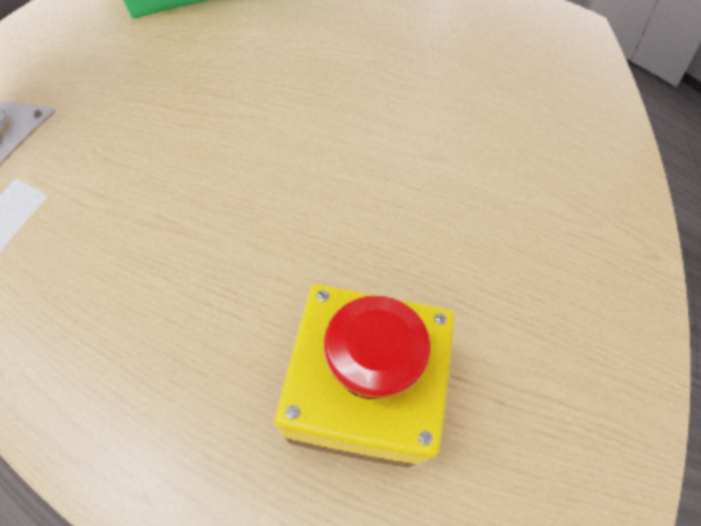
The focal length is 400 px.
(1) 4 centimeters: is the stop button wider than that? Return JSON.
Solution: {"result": true}
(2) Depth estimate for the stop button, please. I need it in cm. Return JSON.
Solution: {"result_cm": 13.6}
